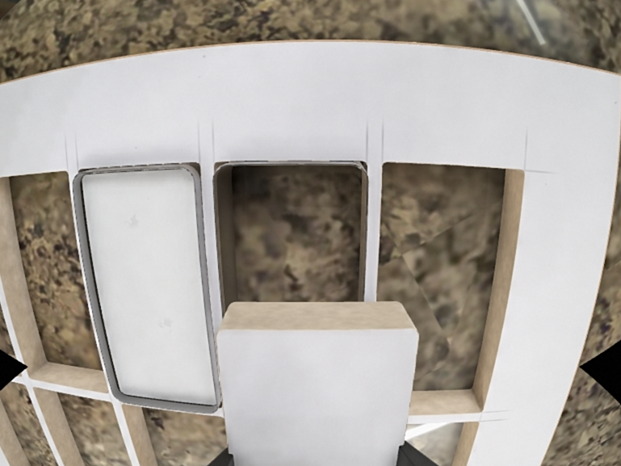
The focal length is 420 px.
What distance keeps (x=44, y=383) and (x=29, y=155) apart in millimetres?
115

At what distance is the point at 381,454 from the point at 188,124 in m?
0.122

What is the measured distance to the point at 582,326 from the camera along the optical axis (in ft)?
0.486

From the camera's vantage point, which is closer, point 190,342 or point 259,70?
point 259,70

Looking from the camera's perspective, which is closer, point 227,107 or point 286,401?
point 286,401

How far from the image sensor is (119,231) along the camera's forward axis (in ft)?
0.492

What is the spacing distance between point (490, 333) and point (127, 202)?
0.511 feet

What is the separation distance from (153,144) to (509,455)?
20.8cm

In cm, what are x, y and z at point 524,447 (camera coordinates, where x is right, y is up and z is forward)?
(10.5, -10.3, 16.6)

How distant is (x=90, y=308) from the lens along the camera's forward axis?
0.160 m

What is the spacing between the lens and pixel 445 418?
0.163 metres

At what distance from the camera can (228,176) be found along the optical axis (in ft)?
0.509

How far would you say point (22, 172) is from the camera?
0.479 feet

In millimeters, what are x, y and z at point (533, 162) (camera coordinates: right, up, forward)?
(79, 26, 133)

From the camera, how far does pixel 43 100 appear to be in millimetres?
138

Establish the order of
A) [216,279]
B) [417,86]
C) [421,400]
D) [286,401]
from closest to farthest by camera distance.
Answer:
1. [286,401]
2. [417,86]
3. [216,279]
4. [421,400]

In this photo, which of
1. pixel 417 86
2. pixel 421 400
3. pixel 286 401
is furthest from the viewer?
pixel 421 400

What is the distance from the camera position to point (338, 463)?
0.347 ft

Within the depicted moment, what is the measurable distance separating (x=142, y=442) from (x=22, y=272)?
0.109 metres

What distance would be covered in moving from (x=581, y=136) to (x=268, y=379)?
13.5 cm

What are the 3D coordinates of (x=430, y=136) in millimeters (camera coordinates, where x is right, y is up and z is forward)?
(40, 32, 134)

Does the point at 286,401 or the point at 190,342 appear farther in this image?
the point at 190,342

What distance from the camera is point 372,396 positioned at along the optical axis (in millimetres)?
101
